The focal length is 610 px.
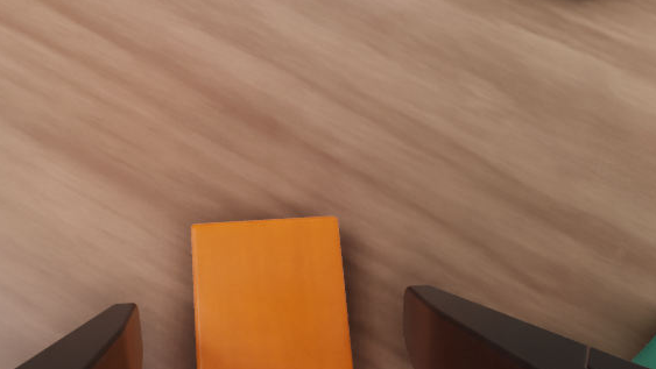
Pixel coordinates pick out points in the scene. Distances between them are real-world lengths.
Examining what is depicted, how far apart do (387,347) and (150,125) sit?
6.9 centimetres

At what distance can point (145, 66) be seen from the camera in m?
0.135

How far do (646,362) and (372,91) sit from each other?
75mm

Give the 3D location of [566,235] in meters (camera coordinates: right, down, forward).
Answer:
(0.049, 0.011, 0.137)

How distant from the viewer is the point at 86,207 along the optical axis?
0.124 m

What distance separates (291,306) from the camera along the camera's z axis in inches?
4.28

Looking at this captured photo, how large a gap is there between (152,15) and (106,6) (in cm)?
1.1

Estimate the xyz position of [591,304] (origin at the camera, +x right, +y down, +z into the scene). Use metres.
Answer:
(0.052, 0.025, 0.134)

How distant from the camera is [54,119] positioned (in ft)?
0.420

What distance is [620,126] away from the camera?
5.76 inches

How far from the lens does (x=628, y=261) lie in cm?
13.7

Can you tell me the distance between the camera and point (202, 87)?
0.135m

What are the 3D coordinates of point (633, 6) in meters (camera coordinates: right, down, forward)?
(0.068, -0.041, 0.155)

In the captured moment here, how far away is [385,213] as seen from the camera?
13.3cm

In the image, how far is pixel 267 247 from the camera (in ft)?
0.365

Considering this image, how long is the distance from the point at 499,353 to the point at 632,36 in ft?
0.339

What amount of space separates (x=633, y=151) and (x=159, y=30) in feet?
0.353

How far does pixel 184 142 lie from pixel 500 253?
0.232 ft
